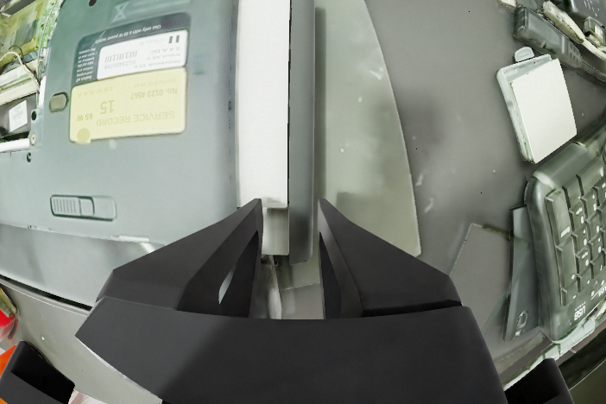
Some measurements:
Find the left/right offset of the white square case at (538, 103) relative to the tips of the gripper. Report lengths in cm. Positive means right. 15.6
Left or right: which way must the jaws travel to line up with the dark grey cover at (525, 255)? right
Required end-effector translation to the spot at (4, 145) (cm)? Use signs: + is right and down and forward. (-19.8, -3.2, 1.6)
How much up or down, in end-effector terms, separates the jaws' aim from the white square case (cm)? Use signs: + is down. -4.6
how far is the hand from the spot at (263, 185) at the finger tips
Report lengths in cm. 1.6
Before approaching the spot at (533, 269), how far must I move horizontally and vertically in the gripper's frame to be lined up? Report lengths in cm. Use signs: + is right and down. (17.9, 6.7)
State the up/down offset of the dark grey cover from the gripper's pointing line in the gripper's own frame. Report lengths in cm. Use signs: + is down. 5.4
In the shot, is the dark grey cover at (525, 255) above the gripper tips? no
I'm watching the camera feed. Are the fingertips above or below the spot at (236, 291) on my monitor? above
